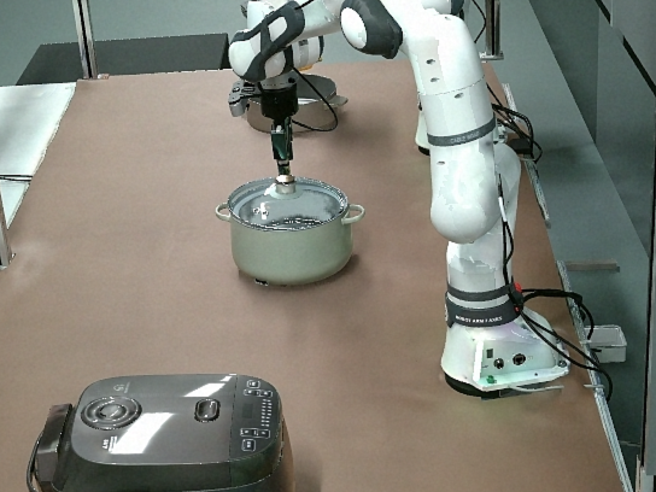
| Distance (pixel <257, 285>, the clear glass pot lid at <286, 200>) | 0.18 metres |
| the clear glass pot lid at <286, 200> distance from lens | 2.77 metres |
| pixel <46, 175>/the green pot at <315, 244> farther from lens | pixel <46, 175> |
